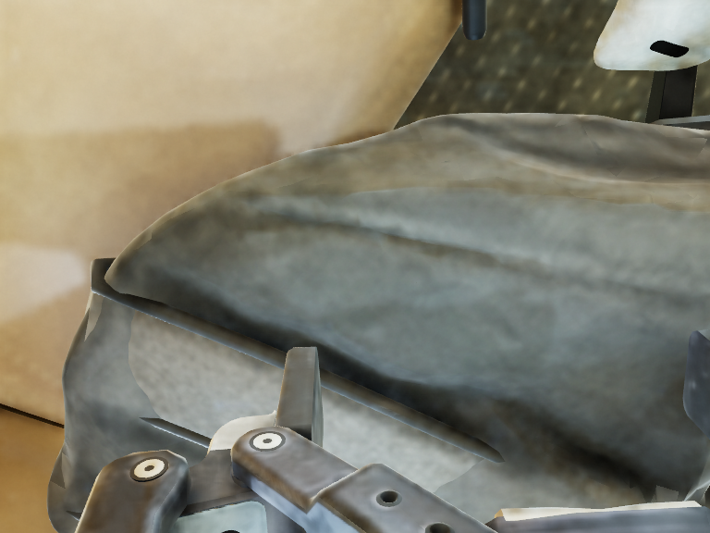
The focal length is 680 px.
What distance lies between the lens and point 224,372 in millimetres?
257

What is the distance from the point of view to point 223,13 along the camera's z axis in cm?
27.3

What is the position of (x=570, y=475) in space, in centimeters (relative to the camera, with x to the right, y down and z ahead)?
(8.1, 7.8, 25.5)

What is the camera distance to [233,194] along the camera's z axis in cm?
23.6

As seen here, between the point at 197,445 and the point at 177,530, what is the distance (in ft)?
0.588

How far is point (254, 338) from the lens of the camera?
0.256 m

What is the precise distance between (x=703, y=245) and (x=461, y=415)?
103 millimetres

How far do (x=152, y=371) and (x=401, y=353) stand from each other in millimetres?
99

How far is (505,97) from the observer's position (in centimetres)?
67.2

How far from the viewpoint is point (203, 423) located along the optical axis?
0.885 ft

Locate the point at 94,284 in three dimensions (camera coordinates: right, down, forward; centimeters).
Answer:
(-9.9, 0.7, 25.9)

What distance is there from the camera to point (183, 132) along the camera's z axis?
30.0 centimetres

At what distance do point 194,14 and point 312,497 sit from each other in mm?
227

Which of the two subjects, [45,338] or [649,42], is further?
[45,338]

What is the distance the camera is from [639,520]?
9.5 cm

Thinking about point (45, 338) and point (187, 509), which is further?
point (45, 338)

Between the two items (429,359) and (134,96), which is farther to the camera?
(134,96)
